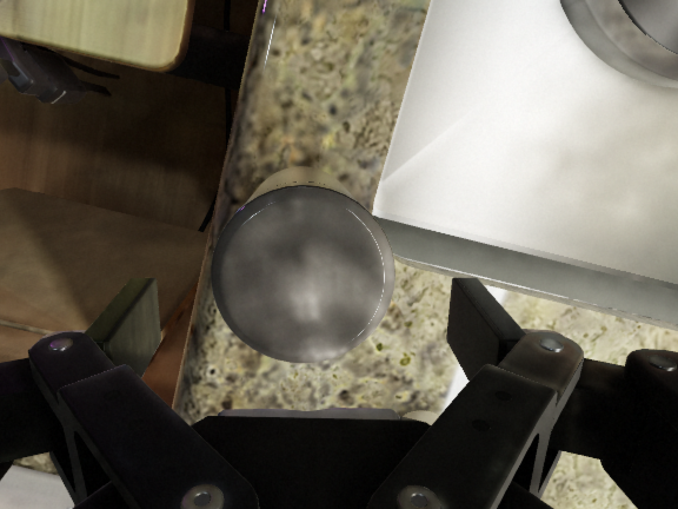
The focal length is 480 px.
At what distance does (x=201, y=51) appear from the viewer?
3.177 feet

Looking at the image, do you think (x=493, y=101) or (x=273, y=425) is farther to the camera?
(x=493, y=101)

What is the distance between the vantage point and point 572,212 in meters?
0.463

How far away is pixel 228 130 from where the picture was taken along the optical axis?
1083 millimetres

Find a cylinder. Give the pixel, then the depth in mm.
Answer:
(283, 303), 171 mm

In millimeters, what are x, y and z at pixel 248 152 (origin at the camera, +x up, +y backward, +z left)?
(61, -283, 54)

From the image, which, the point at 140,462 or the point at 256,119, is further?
the point at 256,119

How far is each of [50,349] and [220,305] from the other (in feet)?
0.263

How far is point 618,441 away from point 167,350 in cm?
49.5

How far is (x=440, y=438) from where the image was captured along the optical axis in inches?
2.70

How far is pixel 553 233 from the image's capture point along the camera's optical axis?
1.531 ft

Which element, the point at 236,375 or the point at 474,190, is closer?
the point at 236,375

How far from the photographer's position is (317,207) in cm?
16.4

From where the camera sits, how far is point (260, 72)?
0.274m

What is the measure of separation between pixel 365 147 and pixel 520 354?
0.208 m

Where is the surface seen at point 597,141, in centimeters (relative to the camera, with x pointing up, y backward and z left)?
(10.0, -45.0, -22.9)

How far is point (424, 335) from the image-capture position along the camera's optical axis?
1.051 feet

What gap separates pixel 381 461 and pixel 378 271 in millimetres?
102
